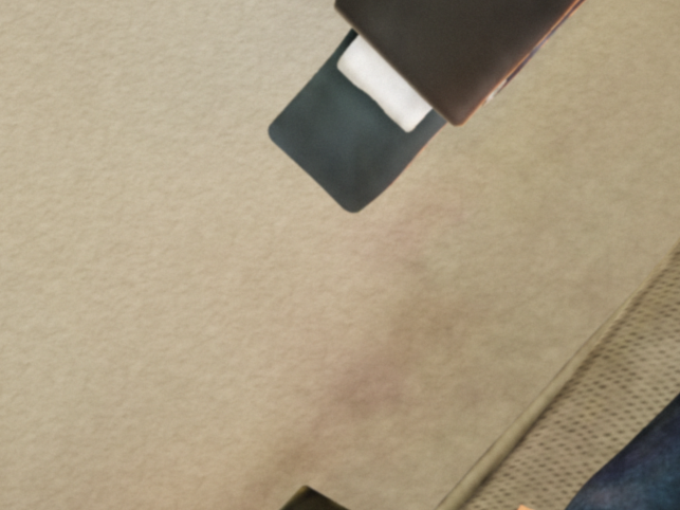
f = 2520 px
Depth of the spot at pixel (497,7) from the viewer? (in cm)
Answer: 36.0
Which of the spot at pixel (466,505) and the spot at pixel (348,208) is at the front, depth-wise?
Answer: spot at pixel (348,208)
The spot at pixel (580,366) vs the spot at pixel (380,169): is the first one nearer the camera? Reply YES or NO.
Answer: NO
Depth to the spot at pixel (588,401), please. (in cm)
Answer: 76.4
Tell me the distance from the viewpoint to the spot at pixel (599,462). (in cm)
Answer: 74.2
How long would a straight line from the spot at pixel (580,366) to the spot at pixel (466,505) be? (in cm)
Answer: 5.9
